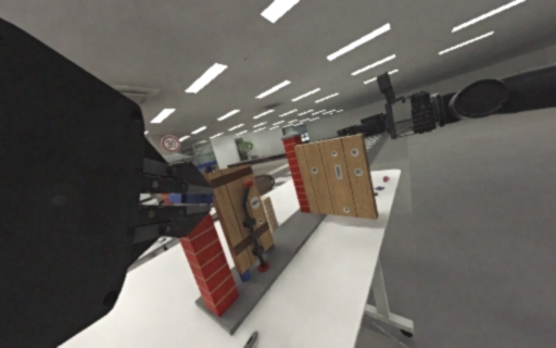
What is the distance between the camera and the gateway at (228, 298)?
A. 0.154 m B. 0.271 m C. 0.088 m
-> B. 0.271 m
What is the distance between the camera and the spot at (274, 293)?
A. 0.287 m B. 0.187 m C. 0.122 m D. 0.440 m
-> A. 0.287 m
What is the distance between the camera and the spot at (431, 281)?
A. 1.040 m B. 0.522 m
-> A. 1.040 m
What is the distance between the camera and the gate at (227, 178)?
A. 0.306 m B. 0.551 m
-> A. 0.306 m
What is the distance between the camera and the drop bolt at (250, 183)?
A. 0.188 m B. 0.320 m C. 0.111 m D. 0.065 m
-> B. 0.320 m
What is the distance between the camera and the spot at (370, 308)?
A. 1.286 m B. 0.895 m
-> B. 0.895 m
how much further is the spot at (553, 307) than the spot at (346, 154) from the cam
A. 0.418 m B. 0.223 m
-> A. 0.418 m
